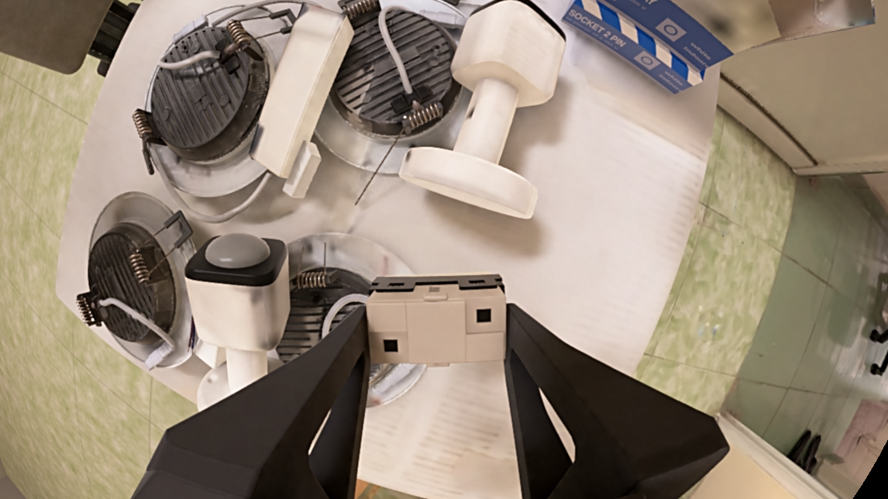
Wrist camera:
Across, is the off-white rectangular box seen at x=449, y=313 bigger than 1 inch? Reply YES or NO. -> YES
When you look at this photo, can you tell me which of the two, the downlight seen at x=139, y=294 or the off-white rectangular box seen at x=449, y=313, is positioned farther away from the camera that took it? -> The downlight is the more distant one.
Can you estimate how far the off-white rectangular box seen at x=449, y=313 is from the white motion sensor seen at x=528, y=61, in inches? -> About 4.7 inches.
